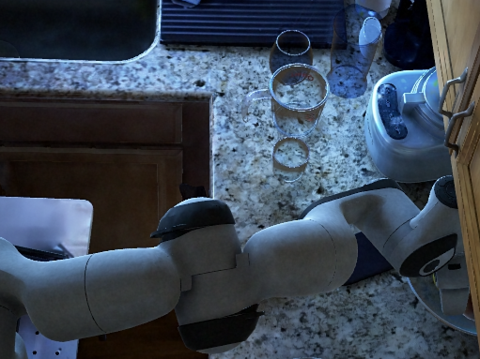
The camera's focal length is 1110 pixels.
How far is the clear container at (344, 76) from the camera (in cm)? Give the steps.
True size ≈ 19.9 cm
Edge pixels: (338, 96), (363, 6)
Size in the image = √((363 - 338)² + (96 - 6)²) = 93 px
Distance = focal length × true size / size in the image = 1110 × 19.9 / 93 = 237.5 cm
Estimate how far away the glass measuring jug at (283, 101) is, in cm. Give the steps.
True size ≈ 13.8 cm
Edge pixels: (275, 128), (297, 63)
Size in the image = √((297 - 275)² + (128 - 63)²) = 69 px
Distance = focal length × true size / size in the image = 1110 × 13.8 / 69 = 222.0 cm
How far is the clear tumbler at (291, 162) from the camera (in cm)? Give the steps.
True size ≈ 8.8 cm
Edge pixels: (291, 137), (291, 182)
Size in the image = 182 - 137 = 45 px
Distance = focal length × true size / size in the image = 1110 × 8.8 / 45 = 217.1 cm
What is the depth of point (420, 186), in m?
2.192
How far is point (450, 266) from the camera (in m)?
1.871
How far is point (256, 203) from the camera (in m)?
2.123
